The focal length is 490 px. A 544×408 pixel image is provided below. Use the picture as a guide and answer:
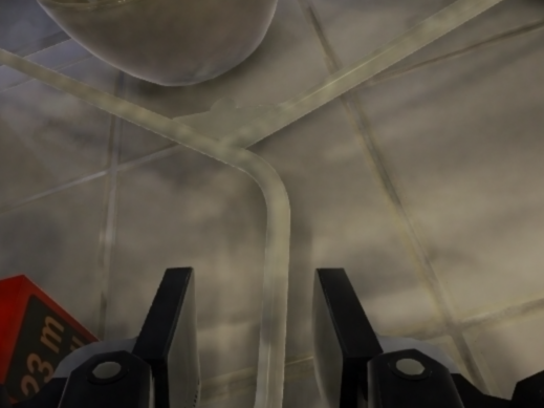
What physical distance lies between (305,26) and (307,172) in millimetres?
101

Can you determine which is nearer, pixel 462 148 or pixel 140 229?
pixel 462 148

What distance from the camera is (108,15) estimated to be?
0.624 feet

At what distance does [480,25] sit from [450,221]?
0.104 metres

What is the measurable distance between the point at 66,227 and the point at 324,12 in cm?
16.8

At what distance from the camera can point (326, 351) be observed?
0.305ft

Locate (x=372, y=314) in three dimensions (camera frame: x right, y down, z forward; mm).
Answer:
(30, 32, 151)

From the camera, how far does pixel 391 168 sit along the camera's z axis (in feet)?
0.598

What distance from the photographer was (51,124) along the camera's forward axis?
10.44 inches

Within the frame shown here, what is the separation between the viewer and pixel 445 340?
0.465ft

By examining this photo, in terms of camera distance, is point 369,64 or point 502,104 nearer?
point 369,64

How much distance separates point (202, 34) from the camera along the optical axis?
0.205m

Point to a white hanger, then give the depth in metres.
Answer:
(223, 142), 0.163 metres

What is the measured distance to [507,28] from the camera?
0.209 m

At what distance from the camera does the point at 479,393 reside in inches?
3.01

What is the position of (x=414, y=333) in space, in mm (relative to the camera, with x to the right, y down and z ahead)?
(40, 36, 145)

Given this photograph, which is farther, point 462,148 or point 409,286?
point 462,148
